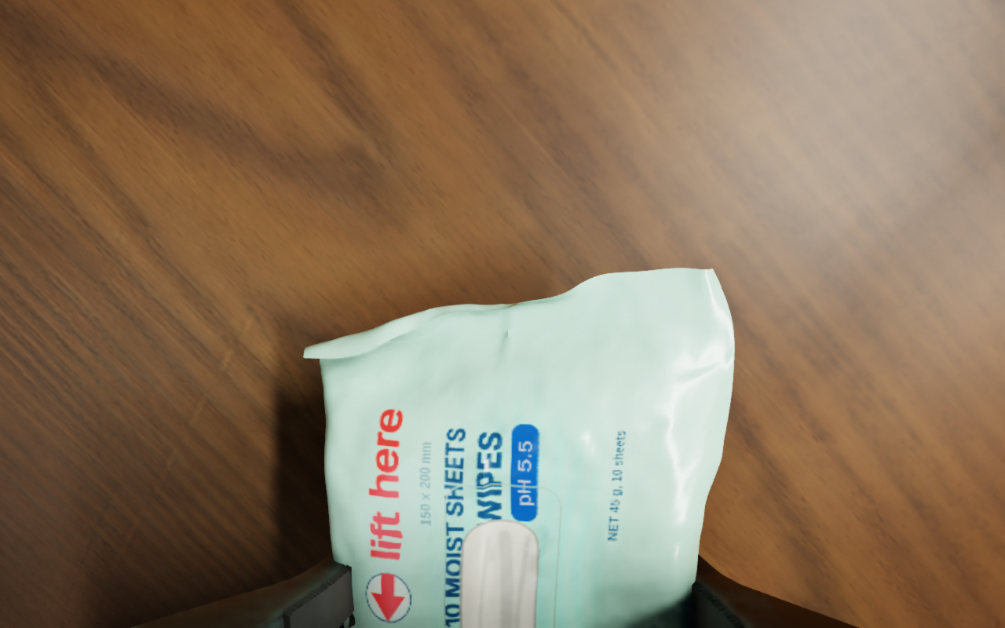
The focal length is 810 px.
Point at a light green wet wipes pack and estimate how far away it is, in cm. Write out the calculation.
Location: (591, 494)
Edges: (324, 447), (722, 447)
Size in pixels = 722 − 324 = 398 px
Physical size ≈ 7.6 cm
Distance = focal length × physical size ÷ size in pixels = 810 × 7.6 ÷ 398 = 15.5 cm
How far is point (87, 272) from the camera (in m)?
0.22
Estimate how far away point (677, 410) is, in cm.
14.4
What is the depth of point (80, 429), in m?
0.23
